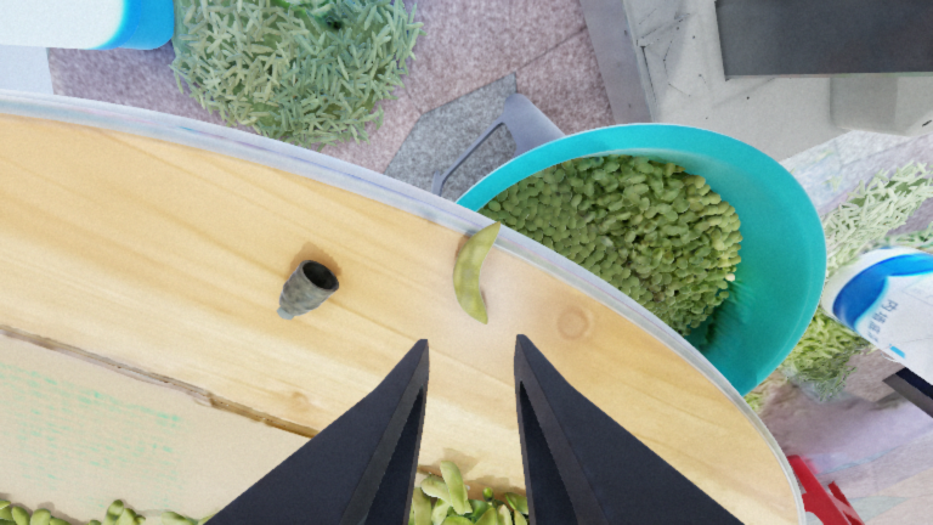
(1) find the forward offset of the dark tapered tube from the fingertips along the gripper's axis
Give it in mm.
Solution: 34
(2) The gripper tips — how far from the teal basin at (746, 343)? Give it in mm.
Solution: 369
(3) How long is a straight line from the fingertips to the spot at (160, 191)? Give it in mm.
Solution: 149
(4) Measure the gap from the fingertips to the green bean pod at (476, 253). Give it in mm.
Solution: 43
(5) which direction should the robot hand go, and how much, to face the spot at (578, 164) straight on
Give it in mm. Count right and up as positive.
Solution: 95, 17
(6) In this wrist-cam shot, is the dark tapered tube on the left or the right side of the fingers?
Solution: left
(7) The spot at (678, 261) — depth? Give it in mm.
Solution: 320
(8) Should you shift left or right to be lined up with the spot at (678, 261)?
Solution: right
